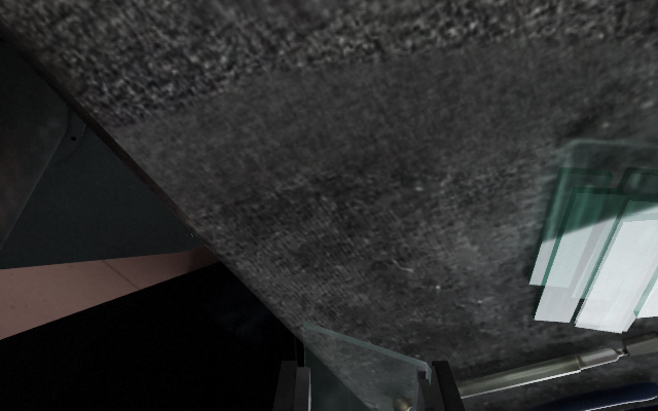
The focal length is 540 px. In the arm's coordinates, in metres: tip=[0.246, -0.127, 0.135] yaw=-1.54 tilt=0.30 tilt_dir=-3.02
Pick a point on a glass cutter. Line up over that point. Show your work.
Glass cutter: pixel (558, 365)
Spot straight below the gripper: (340, 95)
Error right in the picture ≈ 0.146 m
Error up in the picture ≈ -0.205 m
Picture right, in the arm's axes = (cos(yaw), sin(yaw)) = (cos(-1.54), sin(-1.54)) = (0.031, -1.000)
Picture up, in the arm's axes = (-sin(yaw), cos(yaw)) = (1.000, 0.031)
Move = error right × picture right + error up × picture up = 0.146 × (0.031, -1.000) + (-0.205) × (1.000, 0.031) = (-0.200, -0.152) m
Goal = tip + move = (0.246, -0.127) + (-0.200, -0.152) = (0.046, -0.279) m
Length of the move = √((-0.200)² + (-0.152)²) = 0.251 m
Lined up before moving (within 0.02 m)? 0.251 ≥ 0.02, so no
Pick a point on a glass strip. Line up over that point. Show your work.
Glass strip: pixel (634, 249)
Spot straight below the gripper: (340, 95)
Error right in the picture ≈ 0.146 m
Error up in the picture ≈ -0.083 m
Picture right, in the arm's axes = (cos(yaw), sin(yaw)) = (cos(-1.54), sin(-1.54)) = (0.031, -1.000)
Picture up, in the arm's axes = (-sin(yaw), cos(yaw)) = (1.000, 0.031)
Move = error right × picture right + error up × picture up = 0.146 × (0.031, -1.000) + (-0.083) × (1.000, 0.031) = (-0.078, -0.149) m
Goal = tip + move = (0.246, -0.127) + (-0.078, -0.149) = (0.168, -0.276) m
Length of the move = √((-0.078)² + (-0.149)²) = 0.168 m
Lined up before moving (within 0.02 m)? 0.168 ≥ 0.02, so no
